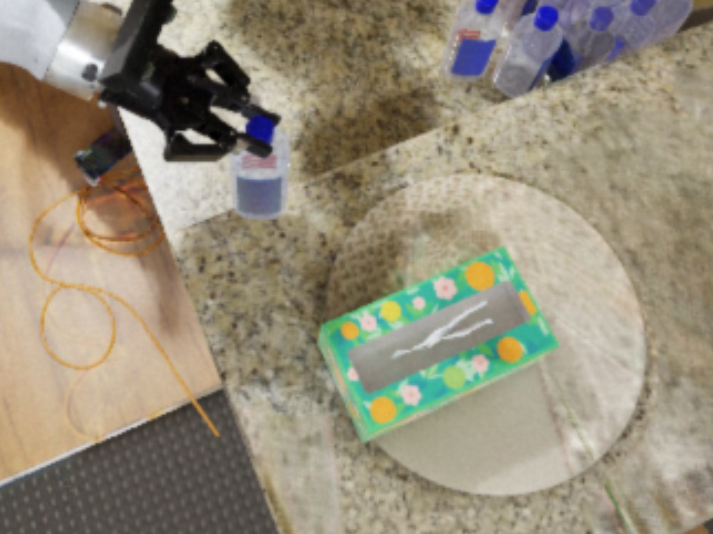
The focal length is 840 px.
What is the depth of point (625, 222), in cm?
105.9
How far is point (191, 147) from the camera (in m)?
0.807
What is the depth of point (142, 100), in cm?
79.7
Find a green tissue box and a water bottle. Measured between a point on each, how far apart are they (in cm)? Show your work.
Green tissue box: at (428, 306), depth ≈ 91.2 cm
Water bottle: at (262, 193), depth ≈ 91.9 cm
Gap in the image plane ≈ 21.8 cm
Depth gap = 91.9 - 91.2 = 0.7 cm
Straight-line distance = √(gap in the image plane² + depth gap²) = √(21.8² + 0.7²) = 21.8 cm
